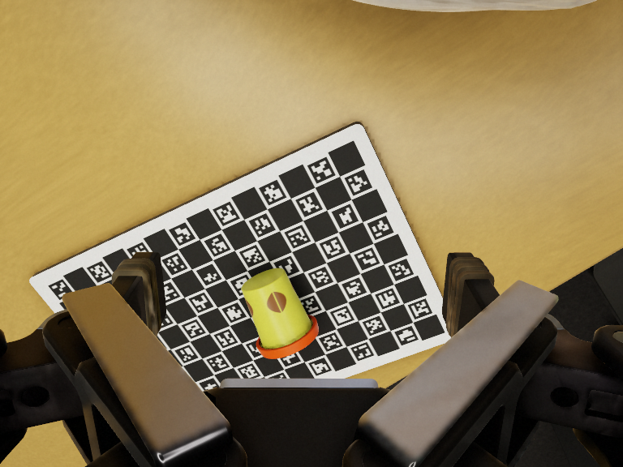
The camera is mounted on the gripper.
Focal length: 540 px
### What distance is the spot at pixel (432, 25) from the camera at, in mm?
348 millimetres

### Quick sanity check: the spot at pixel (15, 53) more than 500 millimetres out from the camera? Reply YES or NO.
NO

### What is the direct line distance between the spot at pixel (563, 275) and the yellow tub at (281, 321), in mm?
225 millimetres

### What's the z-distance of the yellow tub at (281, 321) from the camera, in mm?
400 millimetres

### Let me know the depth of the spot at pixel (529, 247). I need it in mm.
415 millimetres

